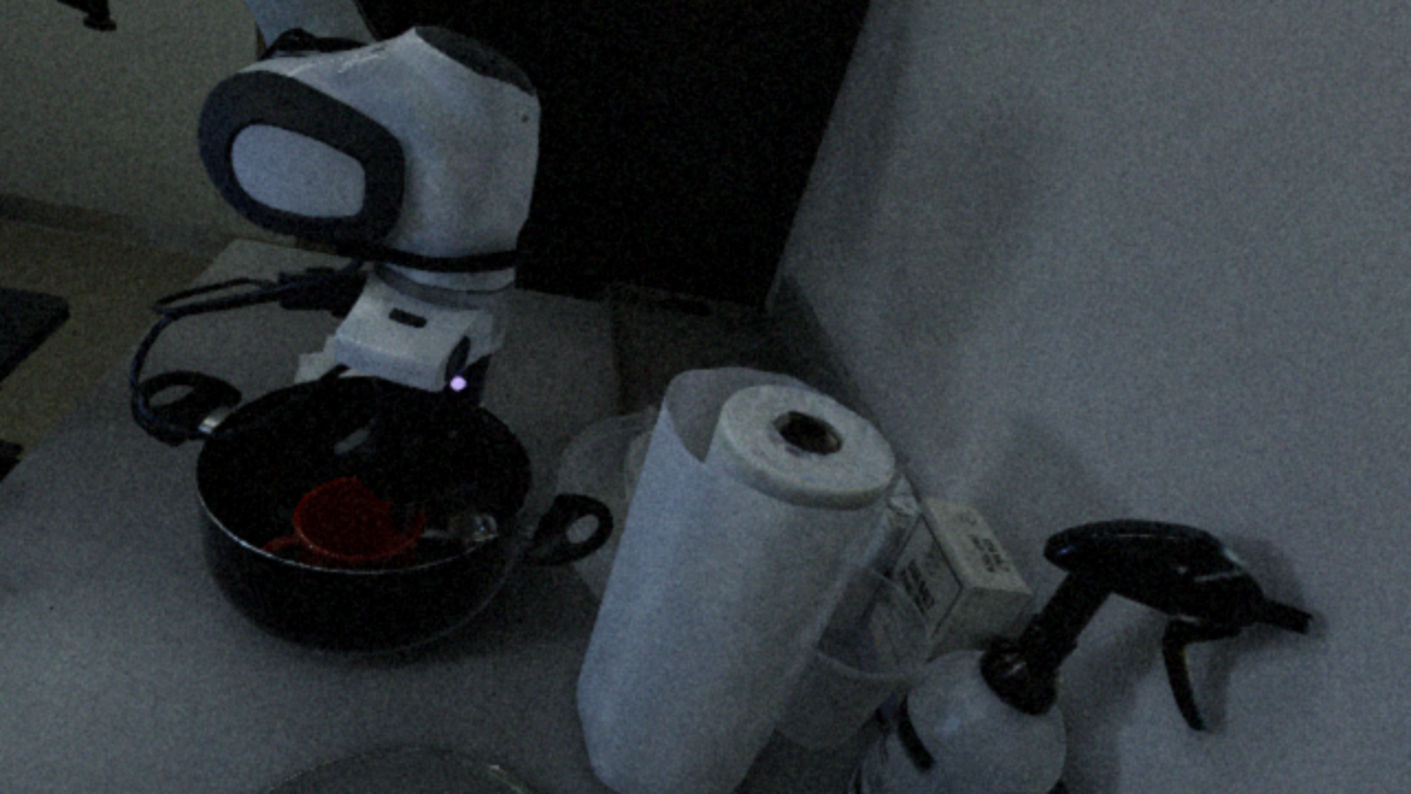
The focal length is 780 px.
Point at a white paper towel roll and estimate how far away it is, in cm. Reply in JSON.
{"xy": [678, 676], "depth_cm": 47.2}
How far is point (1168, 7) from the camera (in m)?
0.552
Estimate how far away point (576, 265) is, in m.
1.231
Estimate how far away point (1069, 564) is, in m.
0.434
